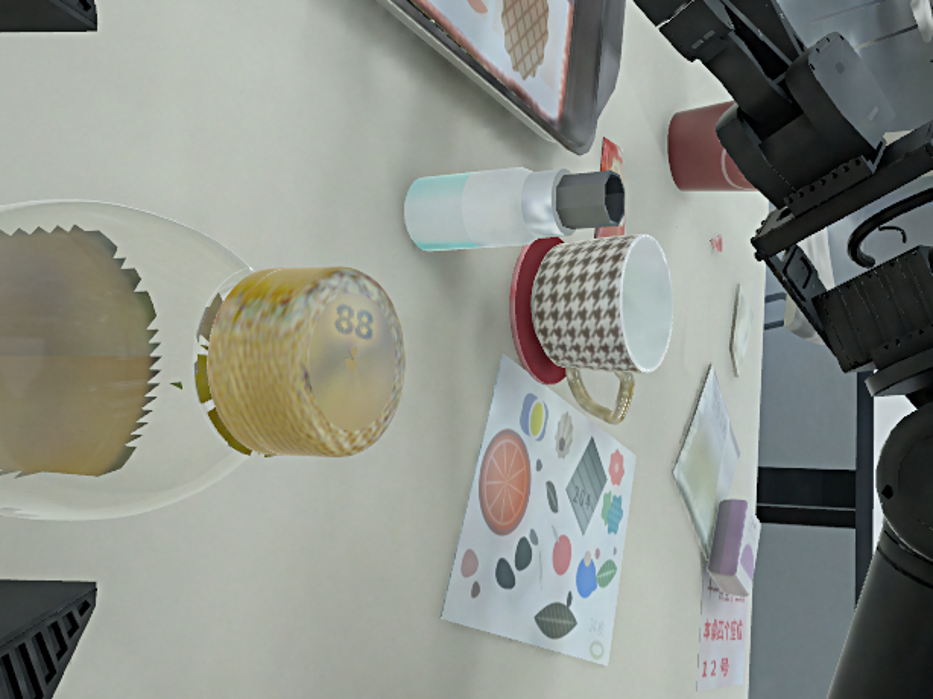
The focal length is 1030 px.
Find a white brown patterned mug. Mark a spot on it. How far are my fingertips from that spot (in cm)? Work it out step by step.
Where the fingertips would meet: at (72, 307), depth ≈ 20.2 cm
White brown patterned mug: at (588, 313), depth ≈ 56.5 cm
Ahead = object depth - fingertip depth = 56.5 - 20.2 = 36.3 cm
Right of the fingertips ≈ 13.9 cm
Down from the fingertips ≈ -0.5 cm
Total distance = sqrt(ahead^2 + right^2 + down^2) = sqrt(36.3^2 + 13.9^2 + (-0.5)^2) = 38.9 cm
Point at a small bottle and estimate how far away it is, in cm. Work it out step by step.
Pixel: (570, 196)
Edge pixels: (404, 213), (624, 199)
Size in the image = sqrt((624 - 404)^2 + (213 - 199)^2) = 220 px
Physical size ≈ 10.4 cm
Distance from the camera = focal length * physical size / size in the image = 1030 * 10.4 / 220 = 48.7 cm
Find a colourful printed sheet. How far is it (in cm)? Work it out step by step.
Pixel: (550, 566)
Edge pixels: (523, 642), (578, 410)
Size in the image = sqrt((578 - 523)^2 + (642 - 410)^2) = 238 px
Physical size ≈ 14.6 cm
Distance from the camera = focal length * physical size / size in the image = 1030 * 14.6 / 238 = 63.2 cm
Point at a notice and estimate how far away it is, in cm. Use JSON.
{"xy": [727, 655], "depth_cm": 90.5}
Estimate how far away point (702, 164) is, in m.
0.783
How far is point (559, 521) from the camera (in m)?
0.629
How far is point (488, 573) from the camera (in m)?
0.556
